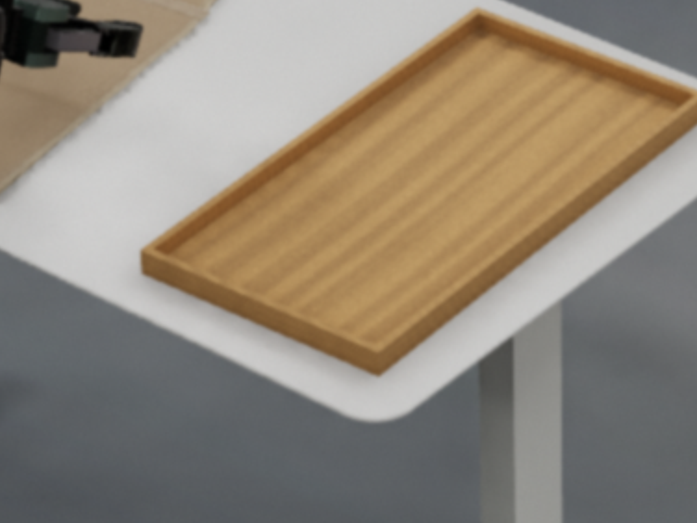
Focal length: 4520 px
The wooden tray near x=291, y=319 is at a depth of 13 ft.
The straight-line distance between the point at x=592, y=425 and the wooden tray near x=291, y=319 is 4 ft.
From the lens, the point at x=684, y=338 is about 17 ft away.
Checking the point at x=429, y=227 against the point at x=154, y=382, the farther from the camera turns out to be the point at x=154, y=382.
Of the point at x=592, y=425 and the point at x=173, y=123, the camera is closer to the point at x=173, y=123.
